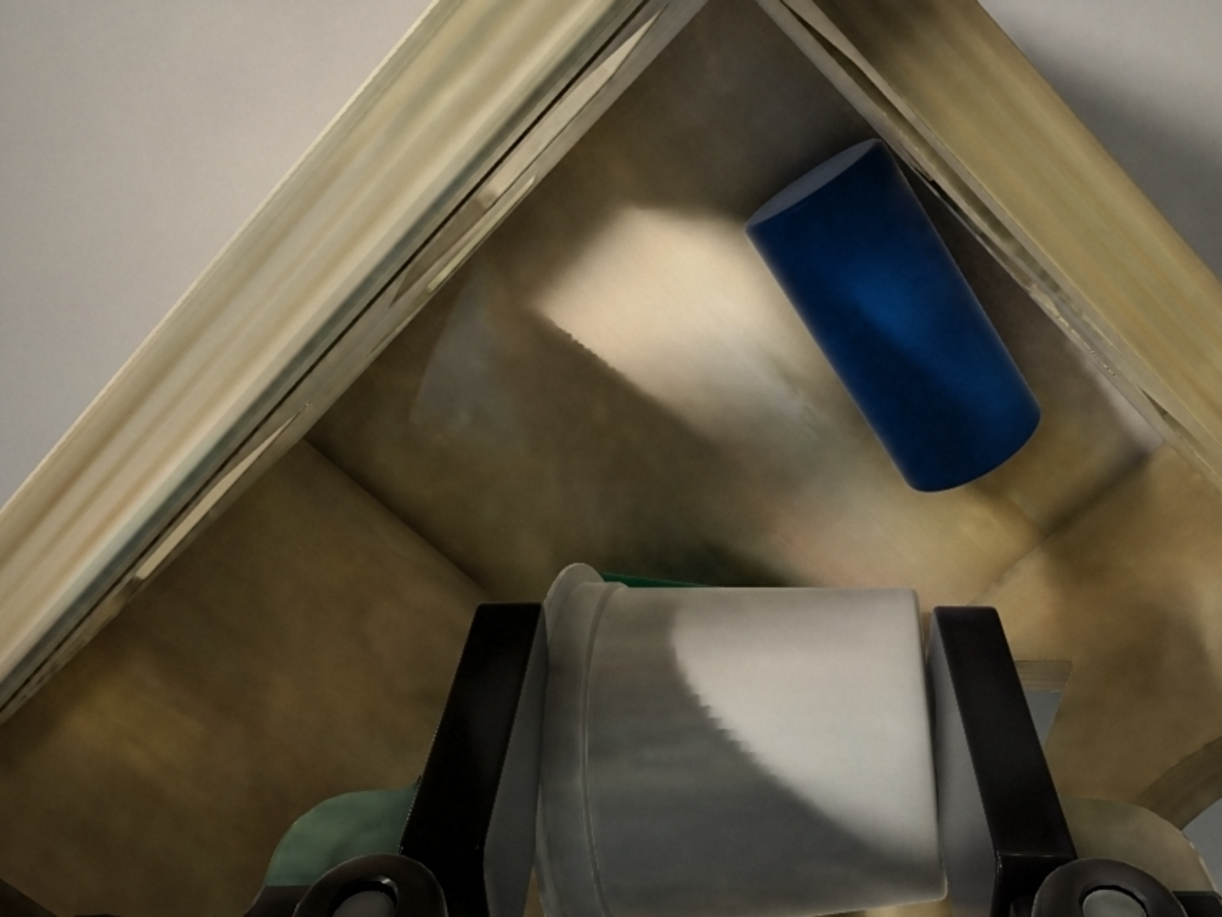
Do you know how wide the blue cylinder located at column 891, row 277 is in mm? Digits only. 28
In the real world, how long is the blue cylinder located at column 891, row 277 in mm? Digits only. 61
How far does the blue cylinder located at column 891, row 277 lie from the point of view of this shot in mm? Digits only. 194
